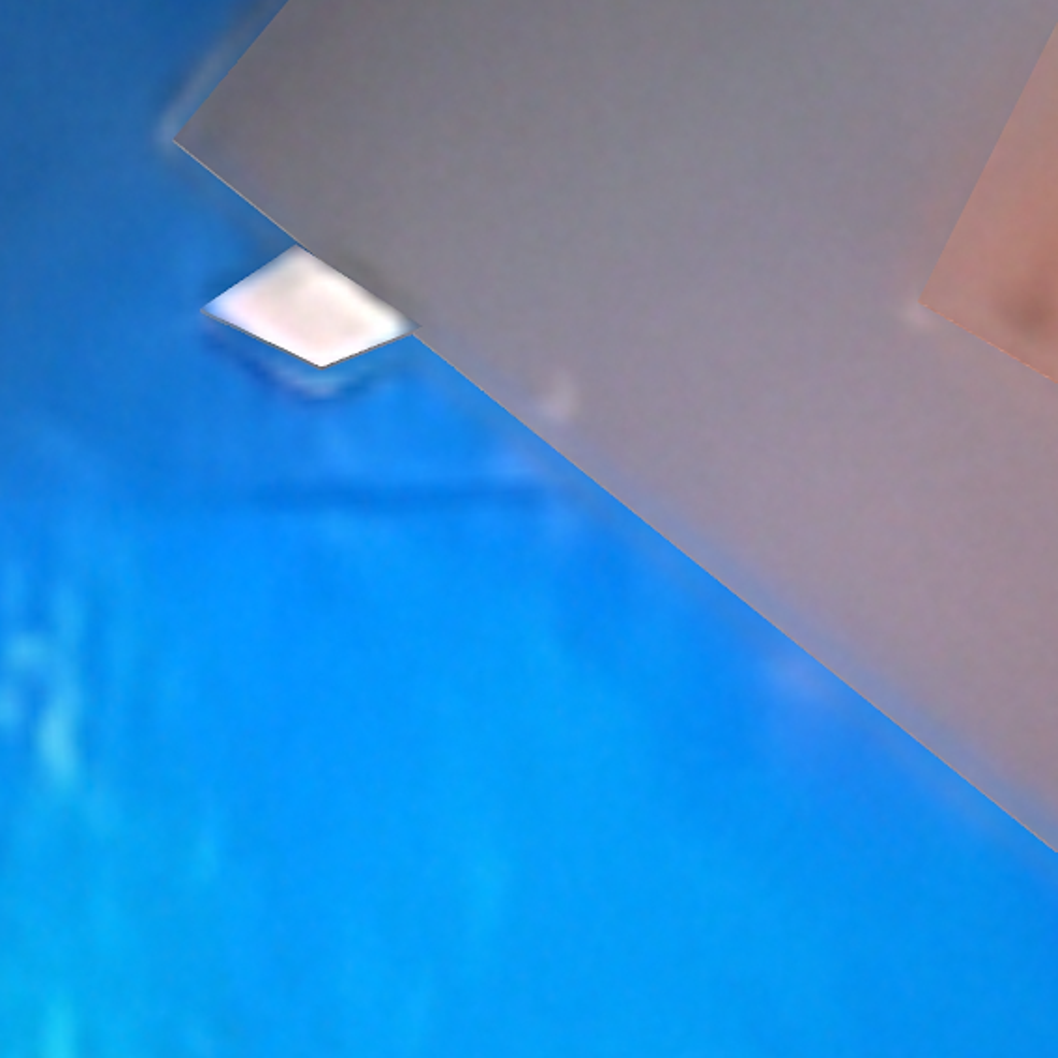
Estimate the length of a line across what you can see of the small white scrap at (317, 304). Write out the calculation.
Physical span ≈ 2.3 cm
Opposite edges: (292, 356), (335, 269)
Span in the image = √((335 - 292)² + (356 - 269)²) = 97 px
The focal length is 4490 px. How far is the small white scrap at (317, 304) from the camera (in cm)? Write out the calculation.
Distance = focal length × physical span / span in the image = 4490 × 2.3 / 97 = 106.5 cm
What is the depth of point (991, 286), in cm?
101.9
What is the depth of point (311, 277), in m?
1.02
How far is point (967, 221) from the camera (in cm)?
102.3
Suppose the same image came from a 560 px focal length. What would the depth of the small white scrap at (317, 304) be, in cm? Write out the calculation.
Distance = focal length × physical span / span in the image = 560 × 2.3 / 97 = 13.3 cm
